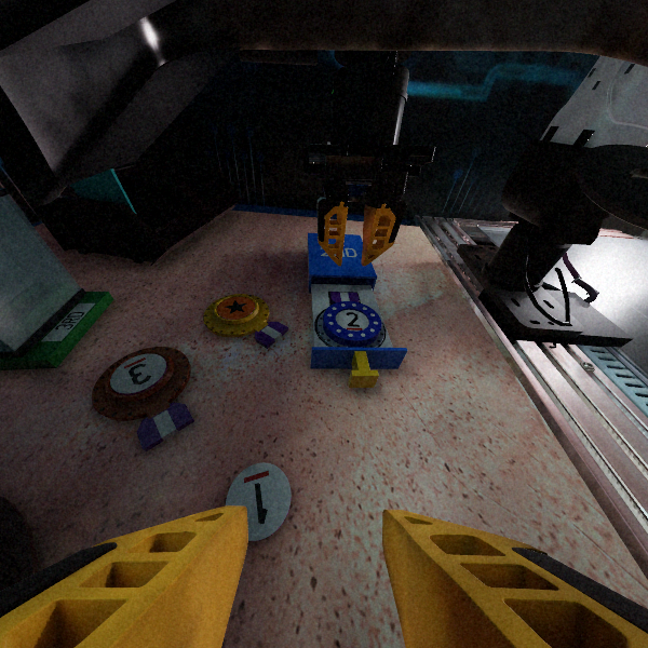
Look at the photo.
1. What's the distance to the plinth at pixel [89, 314] from the camera position?
9.2 in
2. Which has the larger depth value, pixel [118, 355] or the bronze medal at pixel [159, 414]?
pixel [118, 355]
3. How much distance separates the camera from the gold medal at pixel [268, 339]?
9.3 in
4. Is the bezel at pixel [372, 333] out past 4 in from the camera? Reply YES or NO.
YES
5. What's the range from the camera to pixel [625, 105]?
7.7 in
6. Which is further into the scene, pixel [562, 436] or pixel [94, 211]?
pixel [94, 211]
